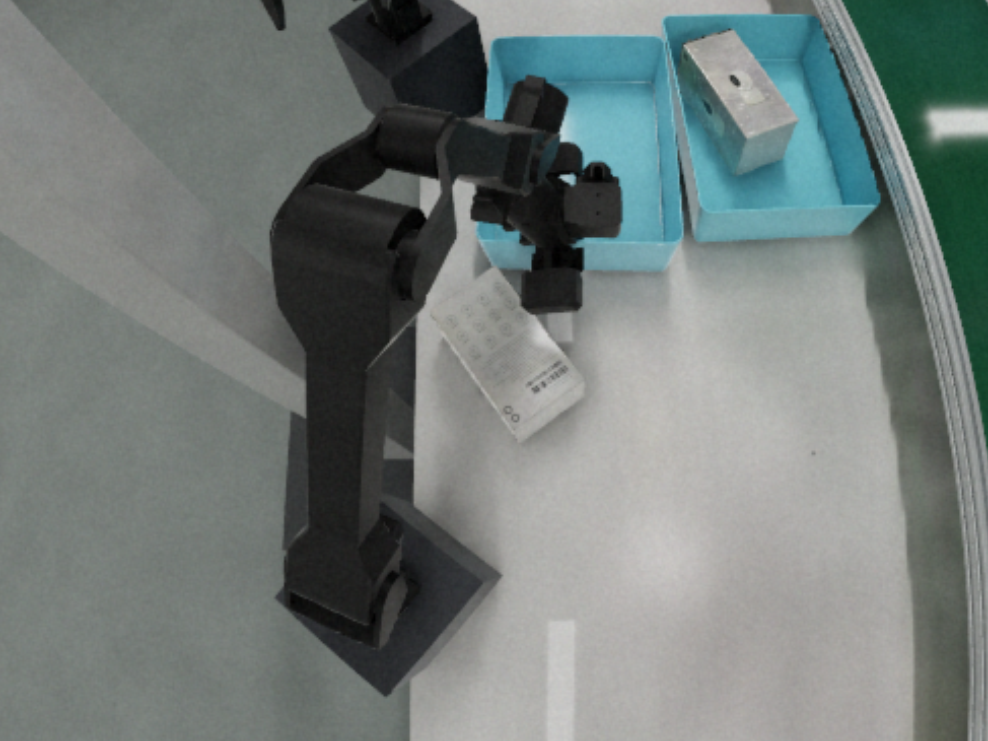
**Looking at the white box at (520, 382), how wide is it?**
The real-world width of the white box at (520, 382) is close to 9.5 centimeters.

**How big is the white box at (520, 382) along its longest side?**
The real-world length of the white box at (520, 382) comes to approximately 17.6 centimeters.

**Quick one: depth of the grey box at (709, 61)?**
Relative to the camera, the grey box at (709, 61) sits at a depth of 80.7 centimeters.

**Depth reading at the white box at (520, 382)?**
The camera sees the white box at (520, 382) at a depth of 70.7 centimeters.

